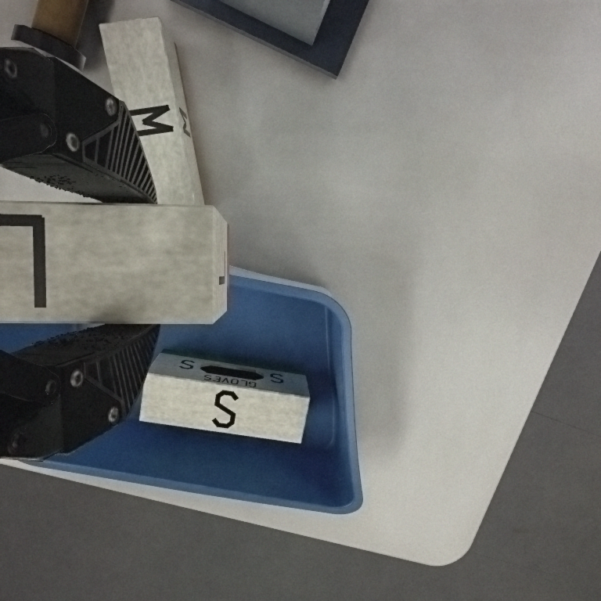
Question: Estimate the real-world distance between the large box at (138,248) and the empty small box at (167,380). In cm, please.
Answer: Around 24.0cm, point to point.

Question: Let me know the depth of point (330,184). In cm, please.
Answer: 43.3cm.

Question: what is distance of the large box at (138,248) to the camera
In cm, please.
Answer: Its depth is about 17.0cm.

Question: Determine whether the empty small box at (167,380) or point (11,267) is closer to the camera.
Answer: Pretty sure it's point (11,267).

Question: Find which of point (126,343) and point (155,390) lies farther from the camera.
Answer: Point (155,390), by depth.

